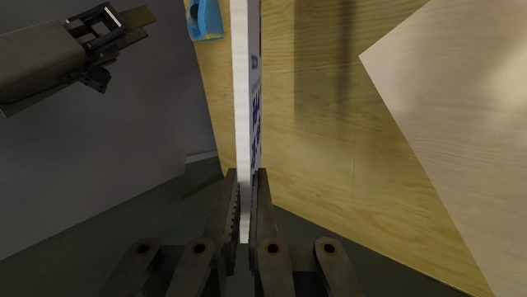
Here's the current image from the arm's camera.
(1) The tape roll: nearer than 20 centimetres to the end effector's fingertips?
Solution: no
(2) Where do I need to move, side to side and up and down, to be pointing at the spot at x=149, y=11? Answer in cm. Reply in plain English.
Solution: 15.4 centimetres left and 10.6 centimetres up in the end effector's frame.
(3) State the distance between the gripper fingertips and the spot at x=201, y=22. Answer in cm. Tell me briefly.
Solution: 36.1 centimetres, roughly.
